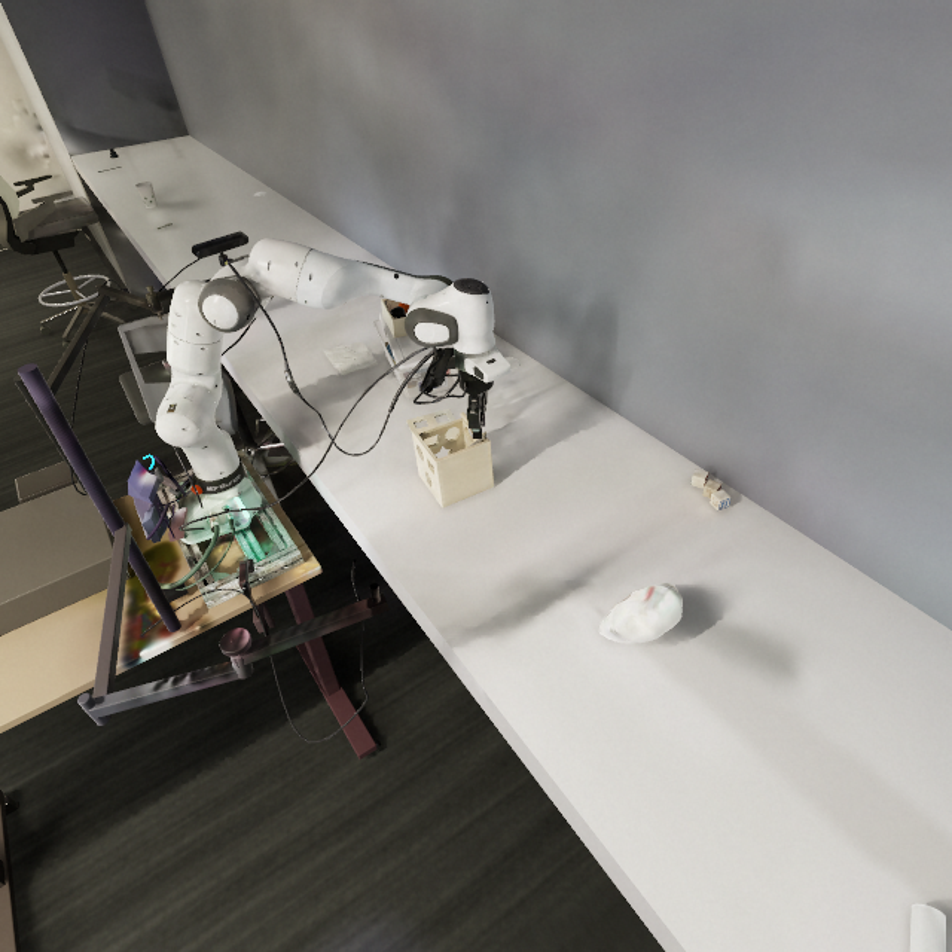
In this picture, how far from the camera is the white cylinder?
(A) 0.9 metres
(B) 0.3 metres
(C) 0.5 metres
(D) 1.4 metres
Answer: A
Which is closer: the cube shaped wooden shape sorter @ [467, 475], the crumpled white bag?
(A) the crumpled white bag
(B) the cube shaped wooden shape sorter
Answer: A
